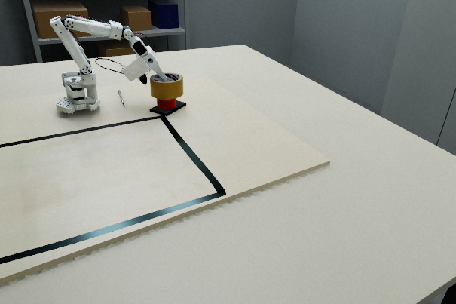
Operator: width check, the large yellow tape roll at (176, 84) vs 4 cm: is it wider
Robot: Yes.
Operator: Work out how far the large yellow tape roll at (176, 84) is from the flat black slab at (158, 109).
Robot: Best guess: 9.9 cm.
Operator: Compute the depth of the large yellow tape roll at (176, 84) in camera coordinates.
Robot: The large yellow tape roll at (176, 84) sits about 103.1 cm away.
